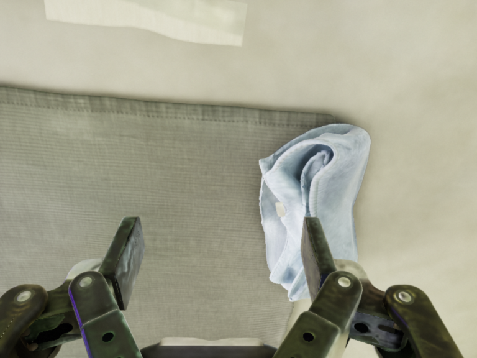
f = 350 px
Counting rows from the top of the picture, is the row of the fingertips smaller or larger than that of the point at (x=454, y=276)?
smaller

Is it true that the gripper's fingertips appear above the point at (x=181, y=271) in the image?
yes

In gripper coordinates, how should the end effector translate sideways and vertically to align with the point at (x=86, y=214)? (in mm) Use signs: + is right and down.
[-125, 72]

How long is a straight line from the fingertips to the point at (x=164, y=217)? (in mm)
144

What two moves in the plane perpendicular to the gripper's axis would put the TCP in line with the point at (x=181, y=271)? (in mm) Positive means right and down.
[-49, 144]

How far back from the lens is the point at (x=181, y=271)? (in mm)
342

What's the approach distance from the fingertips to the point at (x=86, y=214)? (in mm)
107

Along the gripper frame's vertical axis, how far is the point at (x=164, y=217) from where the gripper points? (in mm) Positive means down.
76

